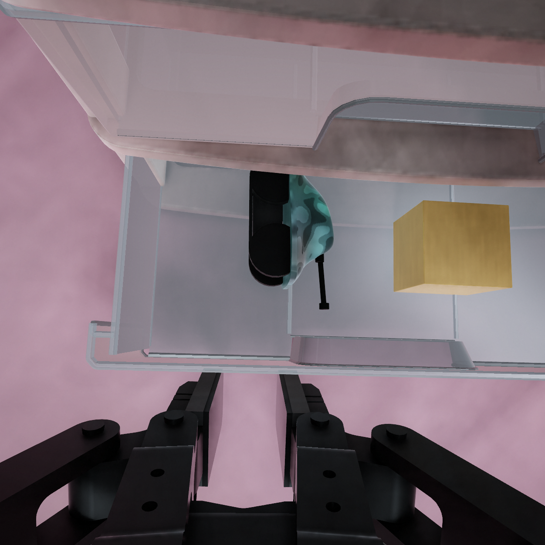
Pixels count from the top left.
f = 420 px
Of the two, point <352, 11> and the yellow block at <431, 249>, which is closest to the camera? Point <352, 11>
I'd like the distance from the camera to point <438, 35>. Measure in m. Roughly 0.071 metres
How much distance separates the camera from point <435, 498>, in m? Roughly 0.086 metres
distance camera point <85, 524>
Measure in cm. Roughly 9.6 centimetres
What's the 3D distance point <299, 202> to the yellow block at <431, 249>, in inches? Roughly 2.1 inches
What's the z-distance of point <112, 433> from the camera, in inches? Roughly 3.9 inches
